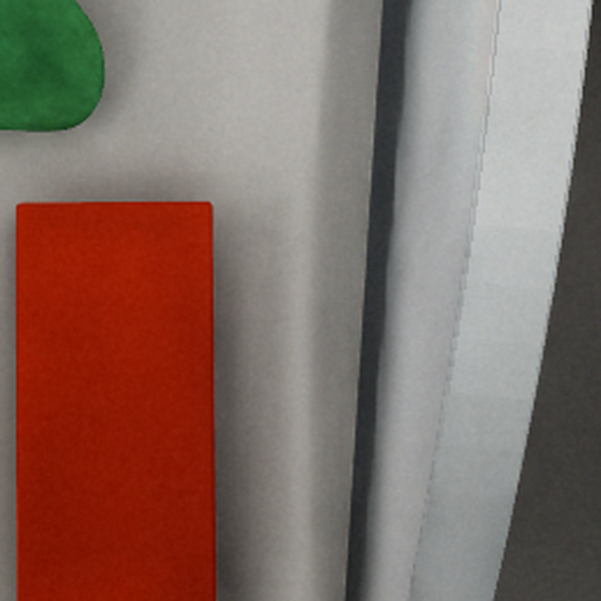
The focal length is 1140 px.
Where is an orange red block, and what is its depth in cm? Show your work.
Location: (121, 576)
Endpoints: (16, 466), (215, 466)
Size in pixels = 215 − 16 = 199 px
True size ≈ 2.9 cm
Depth = focal length × true size / size in pixels = 1140 × 2.9 / 199 = 16.6 cm
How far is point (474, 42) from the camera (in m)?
0.130
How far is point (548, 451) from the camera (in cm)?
29.7
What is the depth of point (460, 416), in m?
0.130
